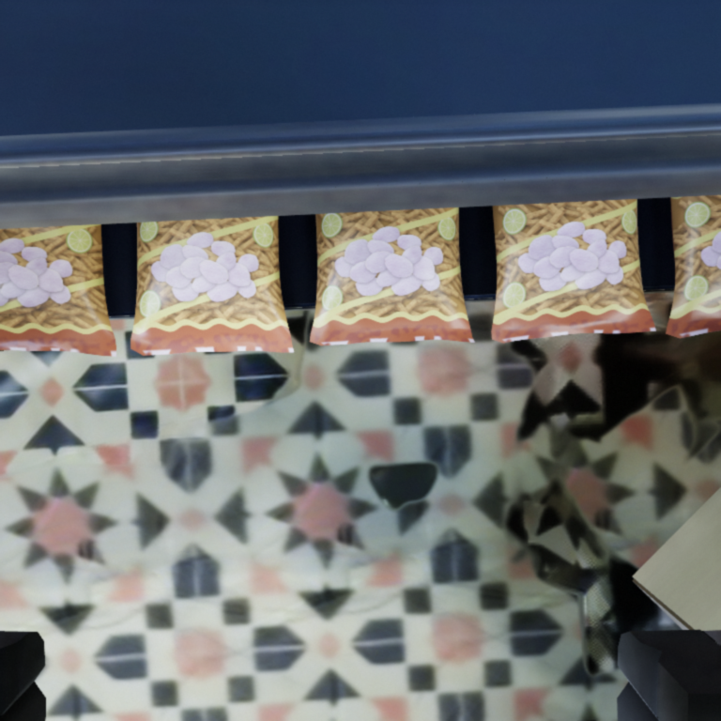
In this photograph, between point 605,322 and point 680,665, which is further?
point 605,322

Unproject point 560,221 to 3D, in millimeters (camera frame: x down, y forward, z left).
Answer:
(-111, 477, -159)

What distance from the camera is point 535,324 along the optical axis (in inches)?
19.52

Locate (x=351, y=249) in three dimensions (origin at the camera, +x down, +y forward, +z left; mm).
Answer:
(-88, 477, 7)

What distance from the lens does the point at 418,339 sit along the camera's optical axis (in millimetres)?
495

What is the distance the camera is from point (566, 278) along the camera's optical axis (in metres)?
0.480

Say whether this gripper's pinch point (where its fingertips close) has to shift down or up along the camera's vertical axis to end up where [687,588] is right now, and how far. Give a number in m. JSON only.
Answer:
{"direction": "down", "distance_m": 0.180}

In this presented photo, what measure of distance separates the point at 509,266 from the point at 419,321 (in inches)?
3.35

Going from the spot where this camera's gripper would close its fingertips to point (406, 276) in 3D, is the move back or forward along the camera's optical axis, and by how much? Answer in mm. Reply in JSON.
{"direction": "forward", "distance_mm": 395}

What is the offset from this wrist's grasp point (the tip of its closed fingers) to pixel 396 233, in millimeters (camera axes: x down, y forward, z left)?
(-144, 390, -32)

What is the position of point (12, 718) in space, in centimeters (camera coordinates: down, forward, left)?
(4.5, 7.6, 4.4)

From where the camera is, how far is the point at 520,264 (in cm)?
48.3

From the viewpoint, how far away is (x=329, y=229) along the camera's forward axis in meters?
0.481

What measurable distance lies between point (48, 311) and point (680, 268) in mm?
512

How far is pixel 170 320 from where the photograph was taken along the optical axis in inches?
19.23

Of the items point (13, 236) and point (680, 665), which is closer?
point (680, 665)

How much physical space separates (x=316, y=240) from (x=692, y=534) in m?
0.509

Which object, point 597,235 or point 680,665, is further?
point 597,235

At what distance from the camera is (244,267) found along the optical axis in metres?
0.478

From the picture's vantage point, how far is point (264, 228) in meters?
0.481

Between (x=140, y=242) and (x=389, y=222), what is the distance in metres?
0.200

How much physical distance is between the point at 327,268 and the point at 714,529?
48.8cm

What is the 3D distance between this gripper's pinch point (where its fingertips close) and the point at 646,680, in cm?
4.1

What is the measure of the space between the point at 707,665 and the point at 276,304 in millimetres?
440

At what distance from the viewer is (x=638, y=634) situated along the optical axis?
78mm
